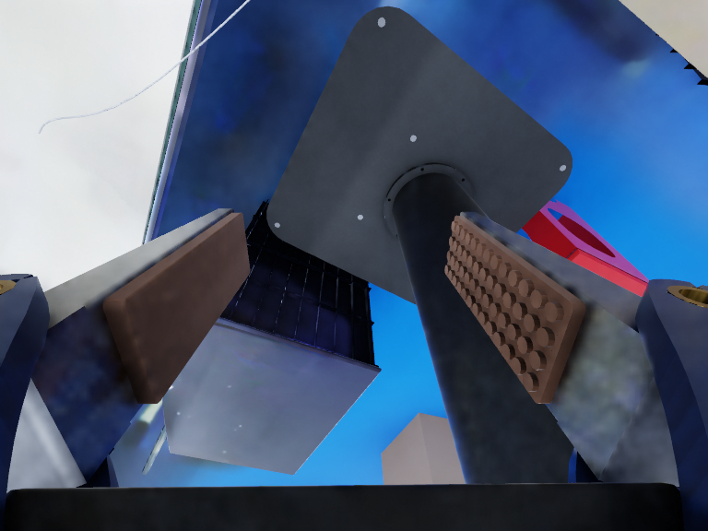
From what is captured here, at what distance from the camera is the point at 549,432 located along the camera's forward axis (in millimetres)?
198

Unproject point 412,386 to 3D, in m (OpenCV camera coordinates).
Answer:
(0.325, 0.674, 1.679)

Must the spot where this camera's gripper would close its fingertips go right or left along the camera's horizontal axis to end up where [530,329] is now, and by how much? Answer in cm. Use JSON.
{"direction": "right", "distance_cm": 3.3}

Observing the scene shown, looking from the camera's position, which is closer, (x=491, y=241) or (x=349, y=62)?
(x=491, y=241)

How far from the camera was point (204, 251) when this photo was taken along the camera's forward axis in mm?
66

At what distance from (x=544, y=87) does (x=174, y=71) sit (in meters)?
1.010

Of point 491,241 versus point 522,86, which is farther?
point 522,86

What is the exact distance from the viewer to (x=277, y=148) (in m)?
0.953

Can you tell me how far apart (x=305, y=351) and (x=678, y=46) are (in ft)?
2.657

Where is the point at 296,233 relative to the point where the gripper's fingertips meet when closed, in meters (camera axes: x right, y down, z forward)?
(-0.132, -0.064, 0.599)

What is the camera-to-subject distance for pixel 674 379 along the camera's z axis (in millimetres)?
25

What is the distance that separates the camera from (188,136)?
3.050ft

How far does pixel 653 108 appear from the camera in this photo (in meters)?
0.901

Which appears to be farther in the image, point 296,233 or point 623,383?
point 296,233

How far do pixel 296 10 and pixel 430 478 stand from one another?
1978 millimetres

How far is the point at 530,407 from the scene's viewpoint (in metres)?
0.214

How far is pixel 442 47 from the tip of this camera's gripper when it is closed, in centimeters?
55.9

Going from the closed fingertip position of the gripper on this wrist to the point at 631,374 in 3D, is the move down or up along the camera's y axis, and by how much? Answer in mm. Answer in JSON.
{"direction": "down", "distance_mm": 23}

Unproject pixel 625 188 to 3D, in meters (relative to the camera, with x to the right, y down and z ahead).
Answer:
(0.936, -0.265, 1.042)

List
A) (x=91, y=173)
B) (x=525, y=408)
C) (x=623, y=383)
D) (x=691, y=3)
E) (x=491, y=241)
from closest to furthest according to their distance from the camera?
(x=623, y=383) → (x=491, y=241) → (x=525, y=408) → (x=91, y=173) → (x=691, y=3)

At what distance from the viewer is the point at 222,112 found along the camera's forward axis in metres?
0.893

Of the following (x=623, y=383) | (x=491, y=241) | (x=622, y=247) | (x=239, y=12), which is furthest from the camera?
(x=622, y=247)

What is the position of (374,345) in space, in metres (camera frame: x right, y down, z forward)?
(0.102, 0.391, 1.481)

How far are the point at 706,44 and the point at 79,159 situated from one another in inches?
31.95

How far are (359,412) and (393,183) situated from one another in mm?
1591

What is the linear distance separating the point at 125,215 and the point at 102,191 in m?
0.025

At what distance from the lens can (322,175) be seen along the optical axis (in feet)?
2.051
